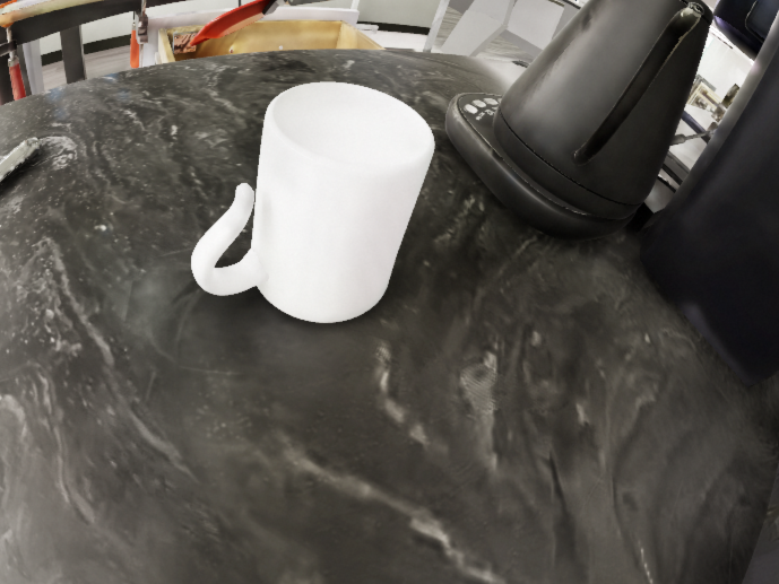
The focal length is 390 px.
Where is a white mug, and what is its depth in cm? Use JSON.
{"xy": [312, 179], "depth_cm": 11.9}
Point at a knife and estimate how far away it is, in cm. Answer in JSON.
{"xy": [26, 153], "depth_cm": 16.6}
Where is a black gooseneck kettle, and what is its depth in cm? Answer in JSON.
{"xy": [593, 103], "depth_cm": 21.1}
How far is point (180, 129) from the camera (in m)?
0.23
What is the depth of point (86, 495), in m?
0.09
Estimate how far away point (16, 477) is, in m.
0.08
